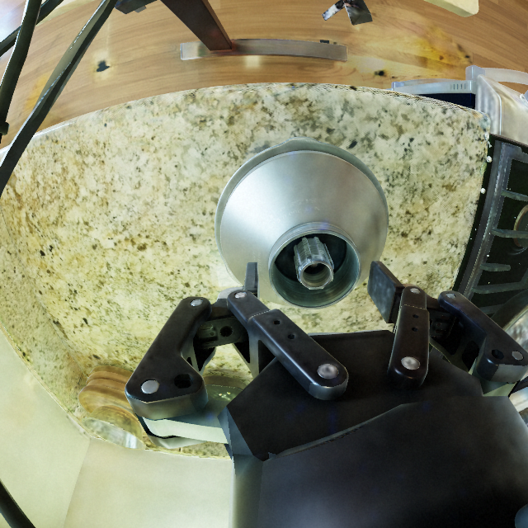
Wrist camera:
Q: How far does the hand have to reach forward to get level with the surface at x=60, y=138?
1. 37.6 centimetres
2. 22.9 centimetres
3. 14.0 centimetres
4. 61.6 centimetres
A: 3
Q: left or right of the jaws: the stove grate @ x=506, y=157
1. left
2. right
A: 2
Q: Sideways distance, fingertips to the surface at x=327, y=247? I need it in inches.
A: right by 0.4 inches
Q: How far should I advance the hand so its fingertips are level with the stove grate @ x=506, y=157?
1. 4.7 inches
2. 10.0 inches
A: 1
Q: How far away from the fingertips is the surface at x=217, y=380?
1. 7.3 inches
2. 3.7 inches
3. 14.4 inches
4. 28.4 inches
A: 3
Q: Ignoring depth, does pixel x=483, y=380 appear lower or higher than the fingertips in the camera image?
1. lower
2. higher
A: 1
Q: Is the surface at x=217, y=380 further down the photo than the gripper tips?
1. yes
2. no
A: 1
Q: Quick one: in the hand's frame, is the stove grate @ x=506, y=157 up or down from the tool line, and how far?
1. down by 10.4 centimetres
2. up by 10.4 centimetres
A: 2
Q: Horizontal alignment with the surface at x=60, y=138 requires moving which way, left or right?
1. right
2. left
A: 2
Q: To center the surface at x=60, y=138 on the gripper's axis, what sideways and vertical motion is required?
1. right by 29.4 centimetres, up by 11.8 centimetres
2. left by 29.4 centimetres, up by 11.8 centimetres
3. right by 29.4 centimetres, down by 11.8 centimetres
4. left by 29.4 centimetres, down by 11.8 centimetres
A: 2
